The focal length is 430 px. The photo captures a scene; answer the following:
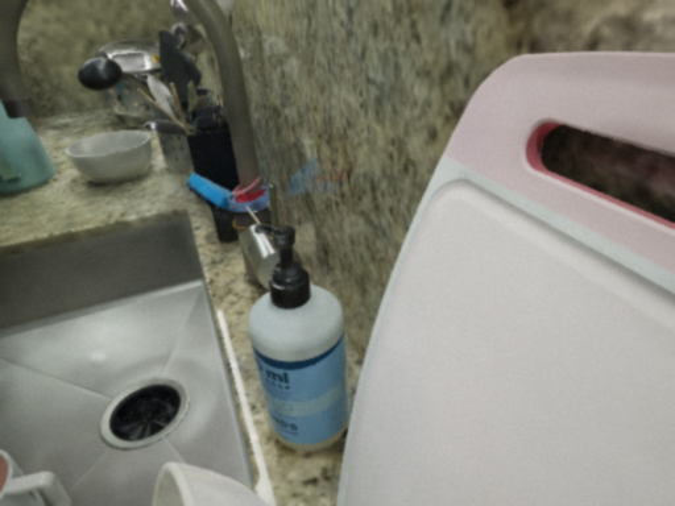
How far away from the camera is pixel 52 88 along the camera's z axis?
4.304ft

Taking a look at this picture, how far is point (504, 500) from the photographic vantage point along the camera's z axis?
0.141m

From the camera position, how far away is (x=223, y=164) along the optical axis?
27.87 inches

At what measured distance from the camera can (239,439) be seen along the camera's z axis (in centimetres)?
52.4

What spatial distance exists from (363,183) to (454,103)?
0.121m

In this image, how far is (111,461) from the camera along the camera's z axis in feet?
1.695

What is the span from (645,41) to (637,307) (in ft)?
0.217

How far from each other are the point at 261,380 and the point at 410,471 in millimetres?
147

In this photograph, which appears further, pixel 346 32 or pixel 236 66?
pixel 236 66

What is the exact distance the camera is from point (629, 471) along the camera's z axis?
10.6 centimetres

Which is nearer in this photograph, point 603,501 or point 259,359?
point 603,501

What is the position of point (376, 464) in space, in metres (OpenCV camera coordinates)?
(0.019, 0.106, 0.217)

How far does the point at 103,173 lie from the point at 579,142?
85.7 cm

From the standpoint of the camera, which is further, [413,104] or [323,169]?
[323,169]

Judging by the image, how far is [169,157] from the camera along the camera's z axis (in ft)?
2.863

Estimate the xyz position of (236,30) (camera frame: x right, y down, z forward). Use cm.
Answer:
(-13.4, -29.4, 57.6)

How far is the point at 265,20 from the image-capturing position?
1.413ft
